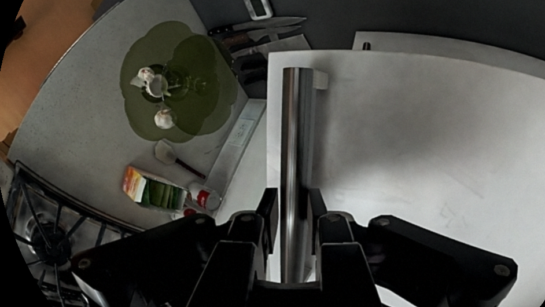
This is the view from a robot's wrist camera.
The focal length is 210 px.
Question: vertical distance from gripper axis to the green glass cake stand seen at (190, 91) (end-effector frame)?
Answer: 0.098 m up

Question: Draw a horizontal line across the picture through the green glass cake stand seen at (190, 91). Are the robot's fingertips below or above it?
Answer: below

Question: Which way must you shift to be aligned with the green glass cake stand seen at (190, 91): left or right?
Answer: left

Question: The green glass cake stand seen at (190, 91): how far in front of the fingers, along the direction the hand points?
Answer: 0.260 m

